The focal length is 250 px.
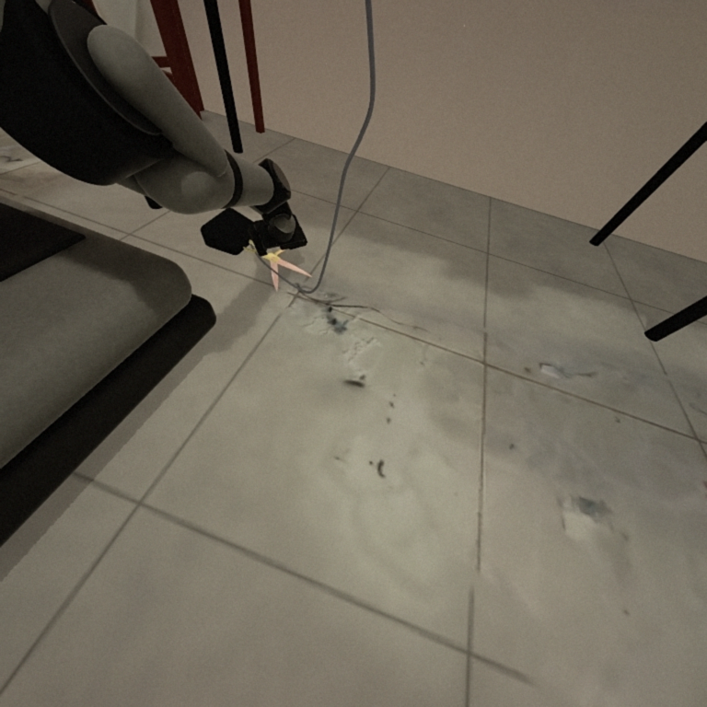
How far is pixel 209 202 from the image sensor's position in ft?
0.834

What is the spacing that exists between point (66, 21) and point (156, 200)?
0.352 feet

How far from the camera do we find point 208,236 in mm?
657

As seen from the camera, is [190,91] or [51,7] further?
[190,91]

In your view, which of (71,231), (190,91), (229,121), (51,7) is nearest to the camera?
(51,7)

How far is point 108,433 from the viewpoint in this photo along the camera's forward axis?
34.8 centimetres

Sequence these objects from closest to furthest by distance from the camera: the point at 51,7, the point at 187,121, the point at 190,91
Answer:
the point at 51,7 < the point at 187,121 < the point at 190,91

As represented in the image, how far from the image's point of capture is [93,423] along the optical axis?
32.3cm

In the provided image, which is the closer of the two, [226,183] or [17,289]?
[226,183]

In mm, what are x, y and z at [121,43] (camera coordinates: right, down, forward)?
(-138, -185, 151)

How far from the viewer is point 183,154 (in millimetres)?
218

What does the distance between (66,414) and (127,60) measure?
365mm

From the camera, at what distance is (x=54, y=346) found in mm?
274

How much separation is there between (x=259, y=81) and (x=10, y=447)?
1.505 metres

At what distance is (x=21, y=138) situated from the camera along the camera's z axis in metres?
0.158

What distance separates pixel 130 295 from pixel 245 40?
1313 millimetres

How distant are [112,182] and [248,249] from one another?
51.8 centimetres

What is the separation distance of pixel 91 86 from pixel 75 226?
0.351 meters

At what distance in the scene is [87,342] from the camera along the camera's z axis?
0.294 meters

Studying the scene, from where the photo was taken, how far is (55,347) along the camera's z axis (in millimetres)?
275

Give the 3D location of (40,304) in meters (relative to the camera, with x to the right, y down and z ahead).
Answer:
(-0.363, -0.057, 0.293)

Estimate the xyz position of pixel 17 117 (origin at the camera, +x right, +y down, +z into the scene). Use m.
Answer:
(-0.200, -0.141, 0.150)

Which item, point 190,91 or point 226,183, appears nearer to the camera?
point 226,183
